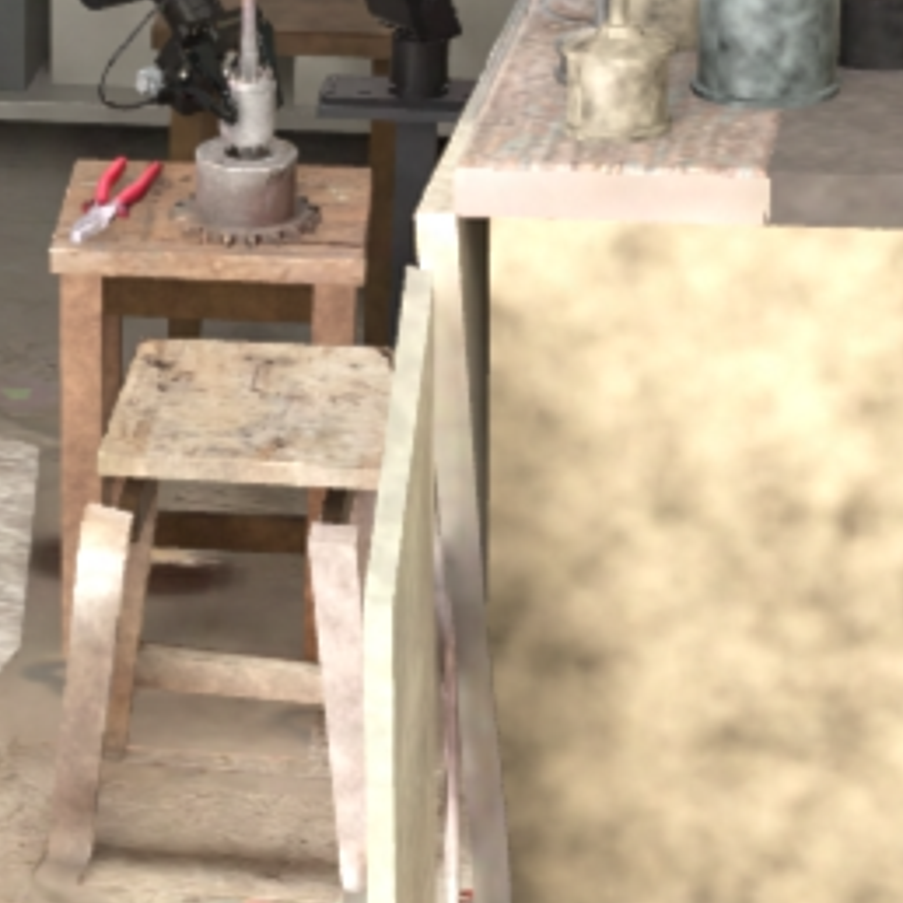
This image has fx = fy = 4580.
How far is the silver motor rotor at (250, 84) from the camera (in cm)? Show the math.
Physical span ≈ 14.1 cm
Endpoints: (245, 160), (255, 19)
Span in pixels = √((255 − 245)² + (160 − 19)²) = 141 px
Depth = focal length × physical span / span in pixels = 4580 × 14.1 / 141 = 458.0 cm
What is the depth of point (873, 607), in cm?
374.6
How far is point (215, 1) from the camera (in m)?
4.505
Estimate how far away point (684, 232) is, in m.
3.635
